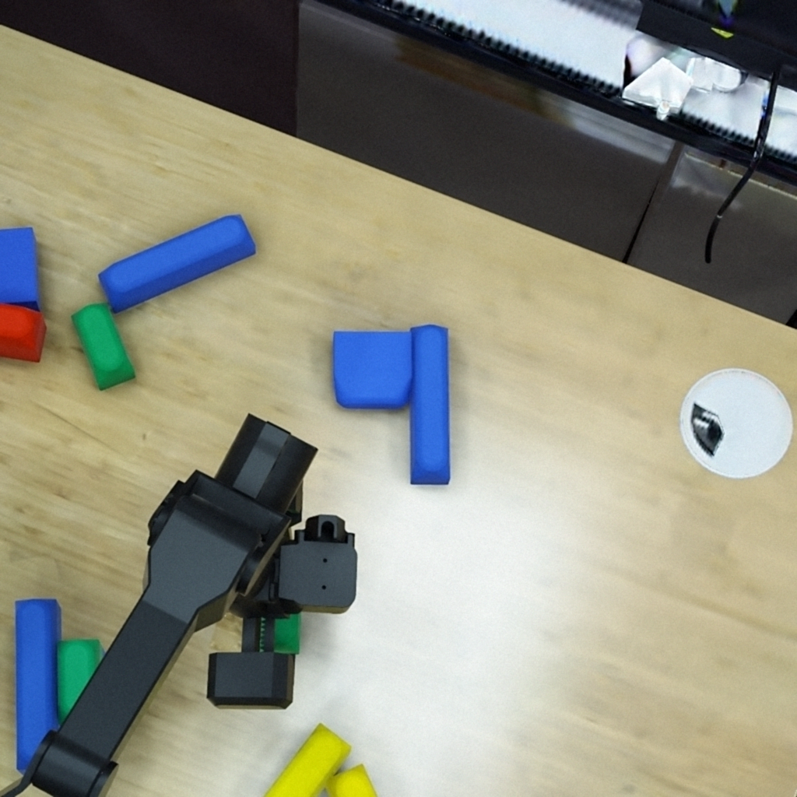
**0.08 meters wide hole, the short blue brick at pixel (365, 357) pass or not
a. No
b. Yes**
b

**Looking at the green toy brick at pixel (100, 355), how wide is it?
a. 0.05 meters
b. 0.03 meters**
b

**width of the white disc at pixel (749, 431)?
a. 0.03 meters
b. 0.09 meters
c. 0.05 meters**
b

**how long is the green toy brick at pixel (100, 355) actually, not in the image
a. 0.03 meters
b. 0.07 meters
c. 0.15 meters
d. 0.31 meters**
b

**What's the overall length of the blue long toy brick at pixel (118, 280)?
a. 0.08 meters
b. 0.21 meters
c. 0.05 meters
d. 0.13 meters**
d

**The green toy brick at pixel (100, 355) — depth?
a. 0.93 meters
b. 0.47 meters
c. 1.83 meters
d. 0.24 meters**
c

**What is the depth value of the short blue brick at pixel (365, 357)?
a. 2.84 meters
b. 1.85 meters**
b

